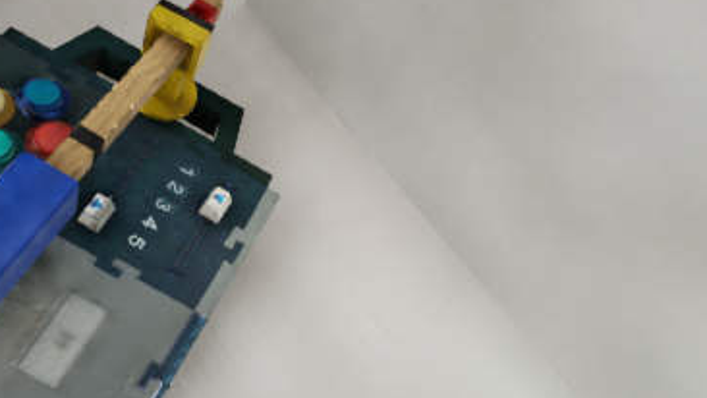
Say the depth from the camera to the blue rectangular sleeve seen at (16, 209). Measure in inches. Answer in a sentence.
From the lens, the blue rectangular sleeve seen at (16, 209) is about 14.4 inches away.
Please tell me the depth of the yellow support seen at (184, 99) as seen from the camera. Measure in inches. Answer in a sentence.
The distance from the camera to the yellow support seen at (184, 99) is 20.2 inches.
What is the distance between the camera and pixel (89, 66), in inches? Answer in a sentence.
The camera sees pixel (89, 66) at a depth of 20.6 inches.
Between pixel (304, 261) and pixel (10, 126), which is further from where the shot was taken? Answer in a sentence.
In terms of distance to the camera, between pixel (10, 126) and pixel (304, 261) the larger belongs to pixel (304, 261).
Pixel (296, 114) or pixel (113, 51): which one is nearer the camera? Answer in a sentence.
For pixel (296, 114) versus pixel (113, 51), closer to the camera is pixel (113, 51).
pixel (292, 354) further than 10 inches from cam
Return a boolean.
true
